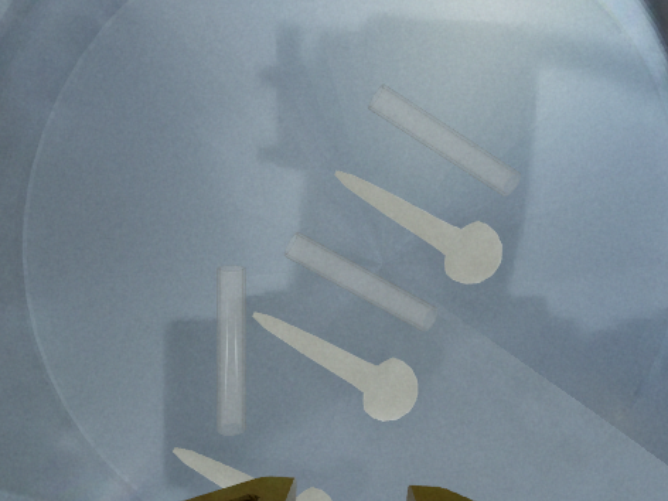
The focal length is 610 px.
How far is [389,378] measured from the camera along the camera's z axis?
0.482ft

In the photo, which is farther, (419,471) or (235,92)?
(419,471)

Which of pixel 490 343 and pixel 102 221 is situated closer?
pixel 102 221

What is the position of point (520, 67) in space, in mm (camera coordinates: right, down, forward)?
(46, -46, 151)

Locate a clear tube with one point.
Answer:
[237,337]

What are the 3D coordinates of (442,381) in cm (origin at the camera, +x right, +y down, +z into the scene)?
(2.9, 3.5, 16.4)

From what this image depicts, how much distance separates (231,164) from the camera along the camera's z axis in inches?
5.64

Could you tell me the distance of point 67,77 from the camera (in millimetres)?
131

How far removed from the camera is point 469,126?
0.151m

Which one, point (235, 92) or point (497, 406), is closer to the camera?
point (235, 92)

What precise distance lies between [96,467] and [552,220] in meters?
0.131

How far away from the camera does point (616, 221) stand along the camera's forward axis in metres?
0.164

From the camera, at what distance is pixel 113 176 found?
13.9cm

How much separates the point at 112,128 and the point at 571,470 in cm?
15.4

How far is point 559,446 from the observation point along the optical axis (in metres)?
0.175

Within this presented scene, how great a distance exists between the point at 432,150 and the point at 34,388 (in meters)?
0.110

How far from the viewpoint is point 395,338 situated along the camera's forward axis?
15.9 centimetres

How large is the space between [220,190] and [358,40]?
48 mm
